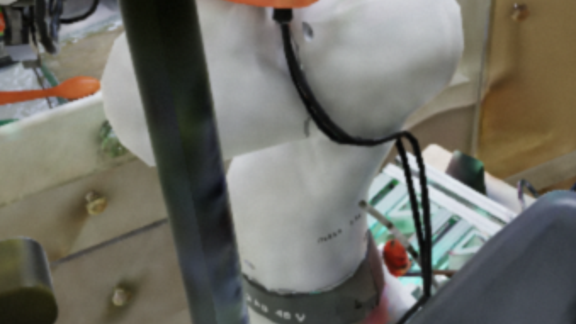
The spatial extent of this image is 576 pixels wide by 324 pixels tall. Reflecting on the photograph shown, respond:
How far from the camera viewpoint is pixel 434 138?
2058 mm

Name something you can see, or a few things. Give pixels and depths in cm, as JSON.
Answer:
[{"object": "orange spoon", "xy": [79, 90], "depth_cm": 149.2}]

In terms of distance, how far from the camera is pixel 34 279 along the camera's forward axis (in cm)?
50.1

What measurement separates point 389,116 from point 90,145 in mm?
583

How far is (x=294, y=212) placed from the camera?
947 mm

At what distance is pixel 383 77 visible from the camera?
0.868 m

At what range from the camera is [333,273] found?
3.283 feet

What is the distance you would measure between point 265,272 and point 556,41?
1.134 m

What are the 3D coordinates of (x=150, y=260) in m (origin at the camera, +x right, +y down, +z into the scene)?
(-0.208, 0.149, 1.926)

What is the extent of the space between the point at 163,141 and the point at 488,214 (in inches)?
33.82

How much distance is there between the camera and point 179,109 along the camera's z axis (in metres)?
0.423

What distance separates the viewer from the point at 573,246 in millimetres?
990

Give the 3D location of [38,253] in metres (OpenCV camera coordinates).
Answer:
(-0.102, 0.037, 0.516)

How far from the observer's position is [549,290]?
96.1 cm
